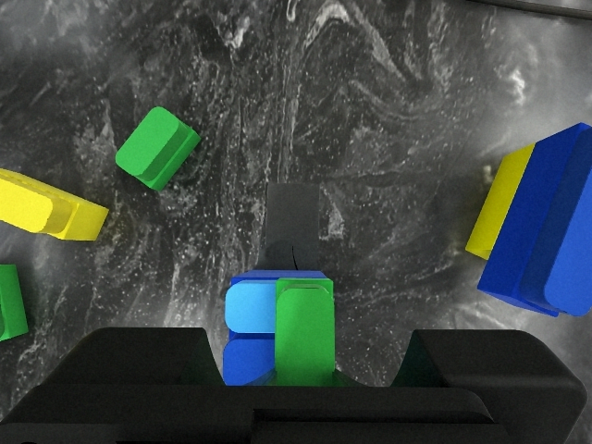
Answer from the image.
[request] Before approaching the yellow toy block at pixel (63, 220), how far must I move horizontally and vertically to be lined up?
Options: 186 mm right, 38 mm up | 186 mm left, 38 mm down | 186 mm left, 38 mm up | 186 mm right, 38 mm down
[reply] 186 mm left, 38 mm up
[request] Is the fingertip distance to the dark cable at pixel (536, 7) shorter than 500 mm?
Options: Yes | No
[reply] Yes
[request] how far forward along the gripper's pointing direction is the yellow toy block at pixel (63, 220) relative to the finger tips
Options: 105 mm | 49 mm | 11 mm | 23 mm
[reply] 105 mm
